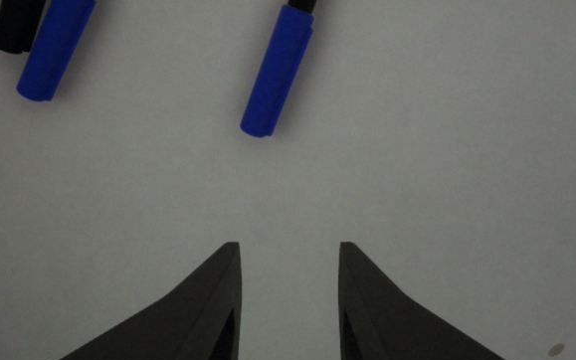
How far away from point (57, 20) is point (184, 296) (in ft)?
0.456

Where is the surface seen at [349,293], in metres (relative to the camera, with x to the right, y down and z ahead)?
(0.011, 0.020, 0.101)

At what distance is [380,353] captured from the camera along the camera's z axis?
0.240ft

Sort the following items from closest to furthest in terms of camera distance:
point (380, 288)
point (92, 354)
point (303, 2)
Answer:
point (92, 354) → point (380, 288) → point (303, 2)

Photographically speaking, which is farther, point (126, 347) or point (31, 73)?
point (31, 73)

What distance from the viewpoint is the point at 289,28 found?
0.617ft

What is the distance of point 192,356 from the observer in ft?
0.253

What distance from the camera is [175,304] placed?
0.279ft

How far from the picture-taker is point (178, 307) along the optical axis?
8.4cm

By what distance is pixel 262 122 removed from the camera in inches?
7.85

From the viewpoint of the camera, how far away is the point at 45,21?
19.3 cm

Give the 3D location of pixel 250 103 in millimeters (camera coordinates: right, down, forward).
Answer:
(-13, -26, 199)

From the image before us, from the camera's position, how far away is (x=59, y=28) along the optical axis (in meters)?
0.192

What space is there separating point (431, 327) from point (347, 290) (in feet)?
0.094

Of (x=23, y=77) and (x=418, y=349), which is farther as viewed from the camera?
(x=23, y=77)

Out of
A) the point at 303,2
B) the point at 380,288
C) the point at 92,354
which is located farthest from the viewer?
the point at 303,2

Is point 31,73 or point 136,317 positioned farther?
point 31,73

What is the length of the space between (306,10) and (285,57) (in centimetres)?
1.7

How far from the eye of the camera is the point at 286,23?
18.8 centimetres

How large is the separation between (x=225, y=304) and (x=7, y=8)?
145 millimetres

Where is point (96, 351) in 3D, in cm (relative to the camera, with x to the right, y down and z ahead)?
(-2.3, 2.1, 7.0)
